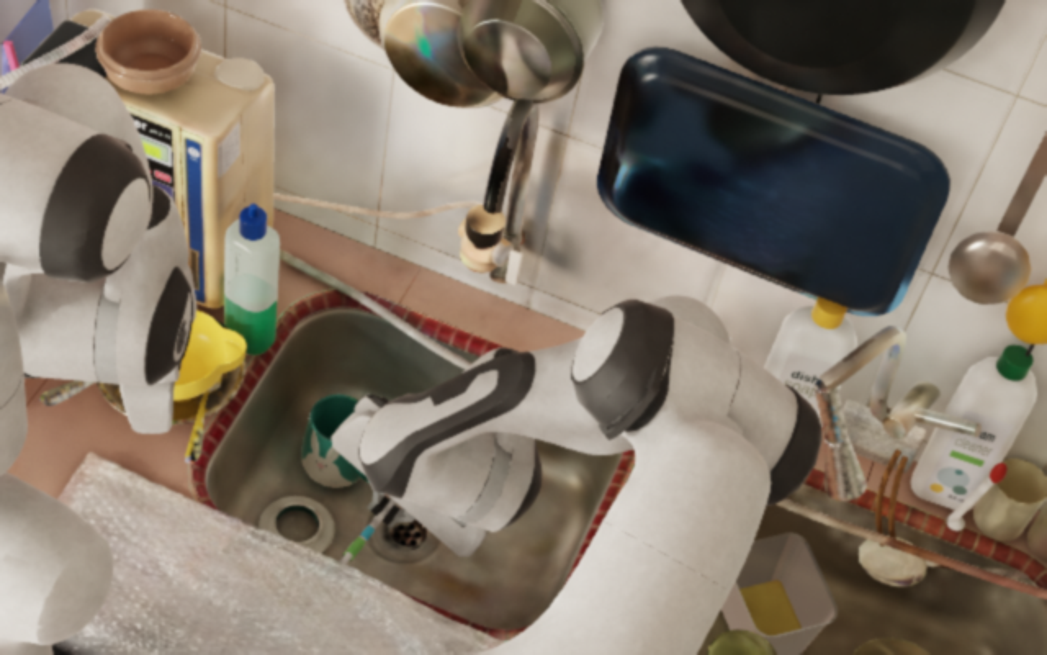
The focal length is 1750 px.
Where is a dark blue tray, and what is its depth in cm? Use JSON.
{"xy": [686, 187], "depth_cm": 177.6}
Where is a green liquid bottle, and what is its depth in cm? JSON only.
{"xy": [260, 297], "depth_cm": 189.1}
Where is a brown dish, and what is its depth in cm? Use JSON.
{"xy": [144, 35], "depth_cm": 182.3}
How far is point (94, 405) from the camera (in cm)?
189.8
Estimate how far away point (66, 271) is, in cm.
117.7
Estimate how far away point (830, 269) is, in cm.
178.0
